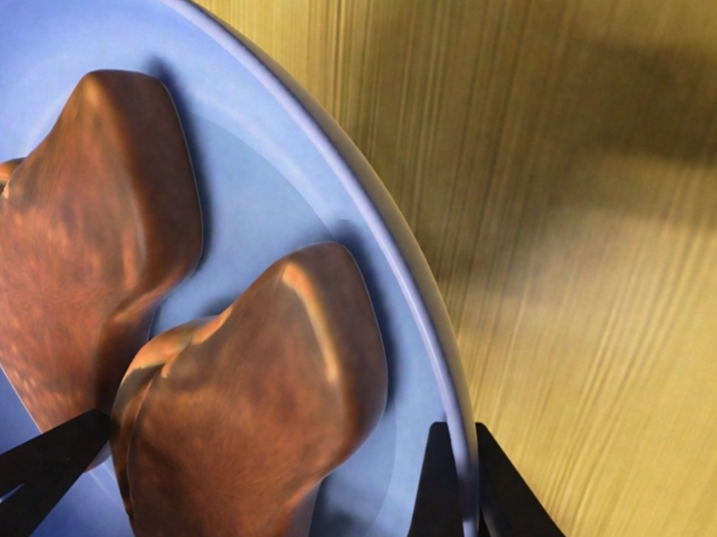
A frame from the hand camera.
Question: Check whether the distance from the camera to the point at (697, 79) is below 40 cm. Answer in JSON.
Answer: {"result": true}

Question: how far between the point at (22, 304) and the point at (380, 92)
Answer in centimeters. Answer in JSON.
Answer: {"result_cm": 21.8}

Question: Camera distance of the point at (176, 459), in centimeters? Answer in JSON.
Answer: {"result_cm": 12.6}

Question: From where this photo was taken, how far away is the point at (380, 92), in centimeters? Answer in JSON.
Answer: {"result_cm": 28.5}

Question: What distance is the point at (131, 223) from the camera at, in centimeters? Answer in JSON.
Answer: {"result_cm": 11.2}

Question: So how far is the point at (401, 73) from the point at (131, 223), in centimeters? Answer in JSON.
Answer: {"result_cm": 21.2}

